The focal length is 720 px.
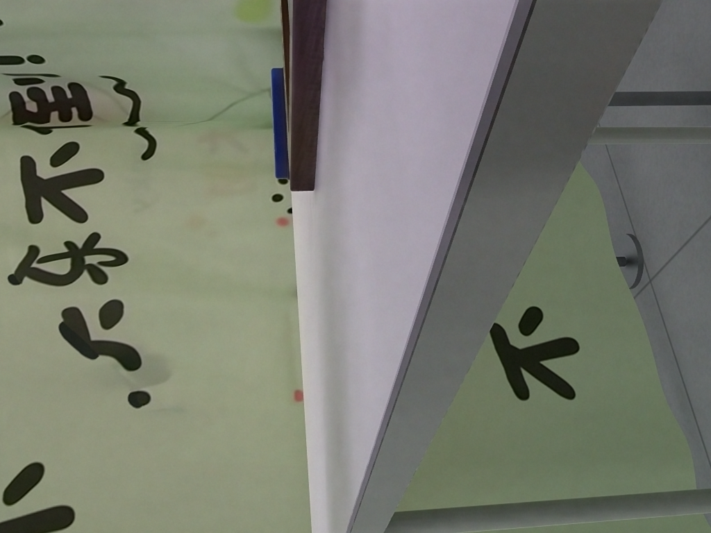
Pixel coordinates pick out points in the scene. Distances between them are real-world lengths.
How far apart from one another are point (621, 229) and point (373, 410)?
1.470 metres

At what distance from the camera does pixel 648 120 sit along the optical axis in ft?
4.730

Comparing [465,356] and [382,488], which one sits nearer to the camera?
[465,356]

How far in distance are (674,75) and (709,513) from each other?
807 mm

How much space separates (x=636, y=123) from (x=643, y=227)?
0.716ft

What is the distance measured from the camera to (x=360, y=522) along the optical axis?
0.320 metres

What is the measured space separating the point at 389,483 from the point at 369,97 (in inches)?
5.67

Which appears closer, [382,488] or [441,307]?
[441,307]

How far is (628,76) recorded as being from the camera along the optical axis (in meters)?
1.517

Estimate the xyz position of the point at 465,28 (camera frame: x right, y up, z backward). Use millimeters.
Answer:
(16, 36, -107)

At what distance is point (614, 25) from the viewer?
0.092 meters

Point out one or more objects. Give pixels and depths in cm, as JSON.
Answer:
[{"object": "brown framed black chalkboard", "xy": [294, 23], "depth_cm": 33.3}]

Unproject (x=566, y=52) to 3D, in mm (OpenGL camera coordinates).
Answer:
(28, 28, -95)

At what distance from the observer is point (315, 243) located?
464 mm

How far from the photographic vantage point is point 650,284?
1459mm

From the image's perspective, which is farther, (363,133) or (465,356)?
(363,133)

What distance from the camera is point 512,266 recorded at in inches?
5.54

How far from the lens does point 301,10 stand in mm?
326
